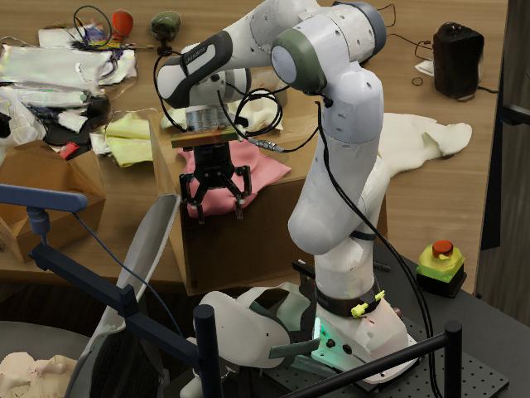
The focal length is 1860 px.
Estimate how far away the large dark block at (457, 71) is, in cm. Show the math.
Physical size: about 18.4 cm
Edges: (457, 23), (457, 99)
Size in pixels = 99 - 23 = 76 px
Depth = focal length * physical size / size in pixels = 1860 * 18.4 / 76 = 450.3 cm
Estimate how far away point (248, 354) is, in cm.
339.6
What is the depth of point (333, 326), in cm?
354.4
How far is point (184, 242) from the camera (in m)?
3.965
